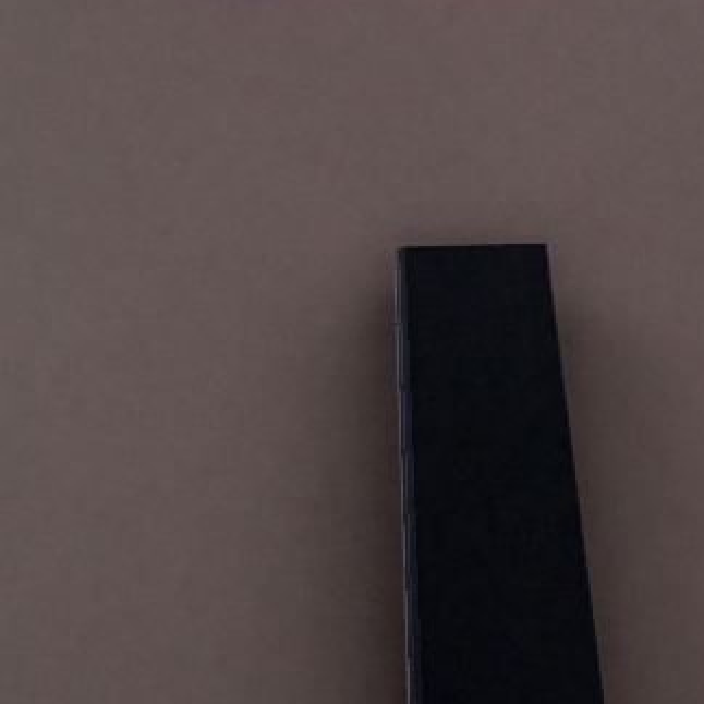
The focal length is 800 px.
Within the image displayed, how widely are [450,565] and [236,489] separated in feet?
0.199

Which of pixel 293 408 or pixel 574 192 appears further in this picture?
pixel 574 192

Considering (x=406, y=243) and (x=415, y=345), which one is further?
(x=406, y=243)

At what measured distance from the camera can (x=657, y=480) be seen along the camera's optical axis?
21.0cm

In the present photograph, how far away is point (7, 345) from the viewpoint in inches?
9.00

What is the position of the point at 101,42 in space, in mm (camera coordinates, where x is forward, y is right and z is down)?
(269, -88, -109)

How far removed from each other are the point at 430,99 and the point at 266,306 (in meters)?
0.087

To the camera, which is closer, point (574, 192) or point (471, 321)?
point (471, 321)

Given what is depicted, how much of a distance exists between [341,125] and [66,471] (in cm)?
13.4

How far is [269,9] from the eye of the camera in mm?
271

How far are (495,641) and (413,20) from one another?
19.4 cm

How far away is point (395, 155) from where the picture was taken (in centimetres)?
24.7

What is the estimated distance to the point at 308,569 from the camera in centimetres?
20.4

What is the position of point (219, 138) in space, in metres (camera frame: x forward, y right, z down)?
(0.252, -0.043, -0.069)

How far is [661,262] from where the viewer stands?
0.757 ft

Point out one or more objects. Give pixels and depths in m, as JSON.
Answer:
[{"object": "black profile", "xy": [482, 463], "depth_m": 0.189}]

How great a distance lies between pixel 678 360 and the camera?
220 mm

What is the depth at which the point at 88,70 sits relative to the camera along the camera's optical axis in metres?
0.265
